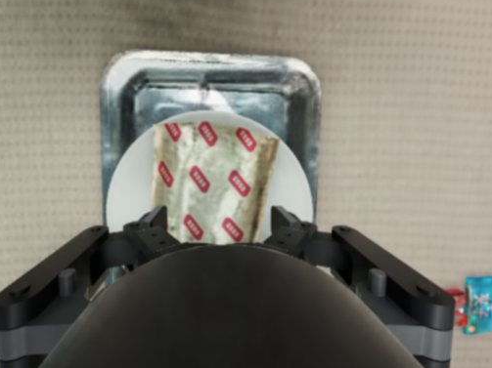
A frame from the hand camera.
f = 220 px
**Give the two-axis move, ignoring depth, that centers the gripper on pixel <4, 92>.
[a] 20cm right, 11cm up
[b] 20cm left, 11cm down
[c] 20cm right, 11cm down
[d] 20cm left, 11cm up**
[d] 20cm left, 11cm up

**Give the two-axis move, ignoring depth, that centers the gripper on pixel <176, 118>.
[a] 4cm right, 8cm down
[b] 4cm left, 8cm up
[c] 4cm left, 8cm down
[d] 4cm right, 8cm up**
[b] 4cm left, 8cm up

**Along the gripper's pointing direction, would pixel <176, 118> lie beyond a 1cm advance?
[a] No
[b] Yes**
[b] Yes

**With 11cm more along my pointing direction, would I still be short of pixel <4, 92>?
[a] Yes
[b] No**
[b] No

